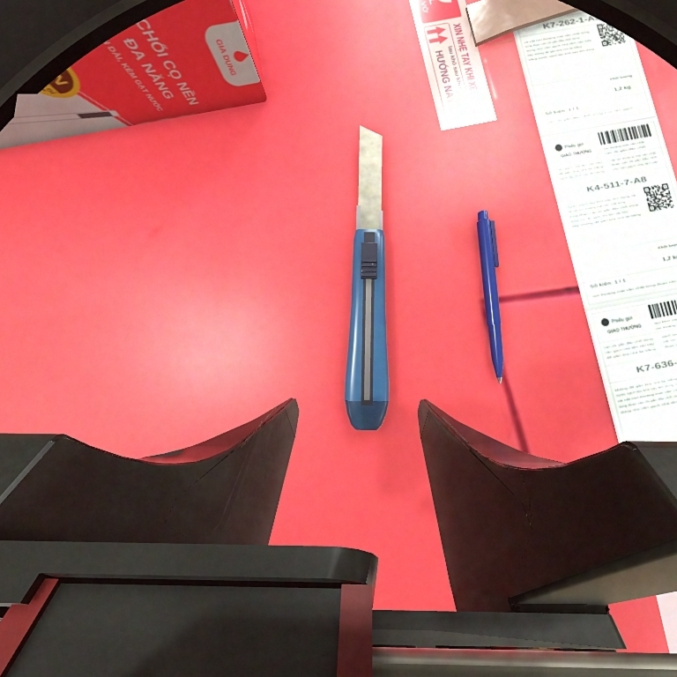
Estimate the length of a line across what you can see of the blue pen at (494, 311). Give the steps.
Physical span ≈ 13.5 cm
Edge pixels: (484, 210), (501, 382)
Apparent span = √((501 - 484)² + (382 - 210)²) = 173 px
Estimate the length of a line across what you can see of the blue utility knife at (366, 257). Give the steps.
Physical span ≈ 23.4 cm
Edge pixels: (366, 128), (366, 430)
Apparent span = 430 - 128 = 302 px
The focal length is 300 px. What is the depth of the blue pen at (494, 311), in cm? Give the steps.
Distance from the camera = focal length × physical span / apparent span = 300 × 13.5 / 173 = 23.4 cm
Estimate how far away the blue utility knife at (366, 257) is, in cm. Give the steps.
Distance from the camera = focal length × physical span / apparent span = 300 × 23.4 / 302 = 23.2 cm
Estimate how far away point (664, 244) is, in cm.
24.1
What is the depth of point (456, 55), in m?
0.26
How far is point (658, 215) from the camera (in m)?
0.24
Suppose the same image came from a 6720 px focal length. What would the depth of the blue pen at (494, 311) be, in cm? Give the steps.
Distance from the camera = focal length × physical span / apparent span = 6720 × 13.5 / 173 = 524.4 cm
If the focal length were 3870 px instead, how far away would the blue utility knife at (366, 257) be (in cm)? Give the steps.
Distance from the camera = focal length × physical span / apparent span = 3870 × 23.4 / 302 = 299.9 cm
